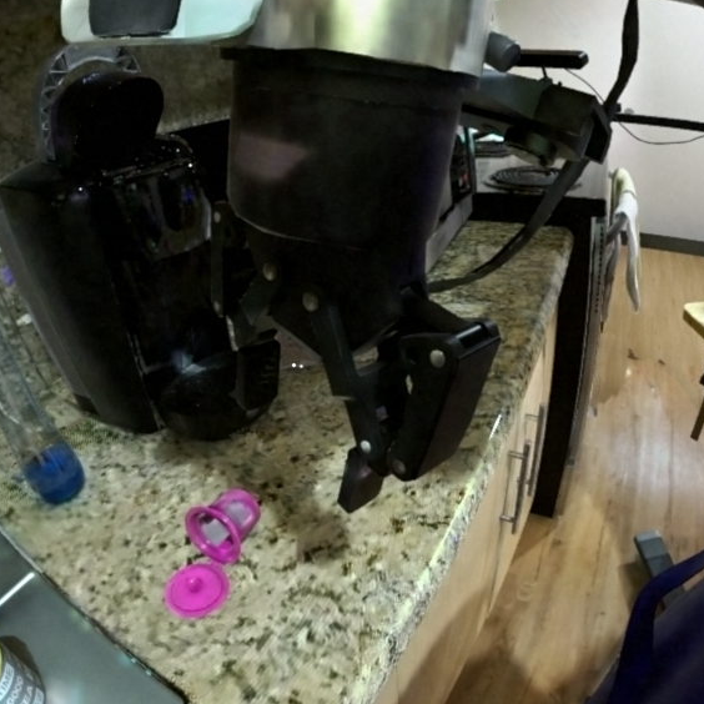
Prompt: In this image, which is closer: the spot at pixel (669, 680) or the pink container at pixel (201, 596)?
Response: Of the spot at pixel (669, 680) and the pink container at pixel (201, 596), the lower depth value goes to the spot at pixel (669, 680).

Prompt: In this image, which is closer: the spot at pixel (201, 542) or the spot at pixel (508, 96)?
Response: Of the spot at pixel (201, 542) and the spot at pixel (508, 96), the lower depth value goes to the spot at pixel (508, 96).

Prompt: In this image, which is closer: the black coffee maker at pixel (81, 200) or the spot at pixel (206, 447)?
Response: Of the black coffee maker at pixel (81, 200) and the spot at pixel (206, 447), the lower depth value goes to the black coffee maker at pixel (81, 200).

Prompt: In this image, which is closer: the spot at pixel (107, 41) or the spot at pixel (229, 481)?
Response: Of the spot at pixel (107, 41) and the spot at pixel (229, 481), the lower depth value goes to the spot at pixel (107, 41).

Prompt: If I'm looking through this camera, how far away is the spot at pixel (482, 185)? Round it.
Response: Along the camera's viewing axis, the spot at pixel (482, 185) is 104 cm out.

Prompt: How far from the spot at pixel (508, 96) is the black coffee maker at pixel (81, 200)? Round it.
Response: As the crow flies, the black coffee maker at pixel (81, 200) to the spot at pixel (508, 96) is 35 cm.

